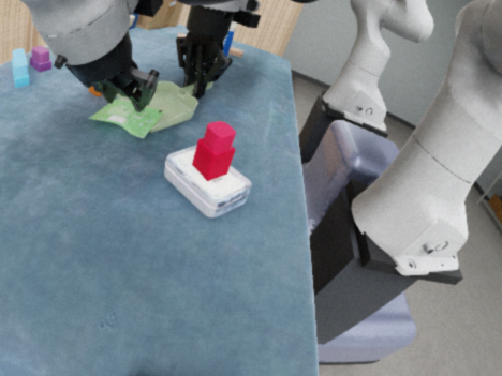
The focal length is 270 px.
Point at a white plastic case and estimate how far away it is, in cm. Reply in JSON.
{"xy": [236, 190], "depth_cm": 30.1}
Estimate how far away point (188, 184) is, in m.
0.289
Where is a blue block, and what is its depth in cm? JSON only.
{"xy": [23, 74], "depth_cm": 31.3}
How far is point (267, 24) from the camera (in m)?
1.437
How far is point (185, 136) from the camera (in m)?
0.396
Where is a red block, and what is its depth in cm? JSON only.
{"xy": [218, 137], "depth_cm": 26.9}
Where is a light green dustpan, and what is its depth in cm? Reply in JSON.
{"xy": [179, 105], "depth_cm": 46.0}
